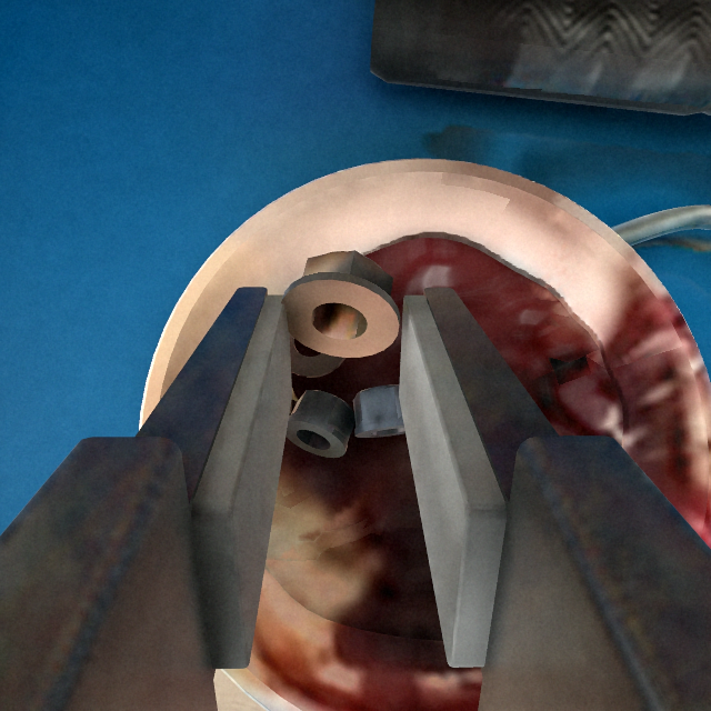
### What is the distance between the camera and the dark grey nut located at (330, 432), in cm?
12.3 cm

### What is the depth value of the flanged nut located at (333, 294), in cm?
7.8 cm

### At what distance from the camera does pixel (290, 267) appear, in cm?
13.4 cm

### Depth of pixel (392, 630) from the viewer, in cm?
13.7 cm

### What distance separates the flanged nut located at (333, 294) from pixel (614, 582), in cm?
5.6 cm

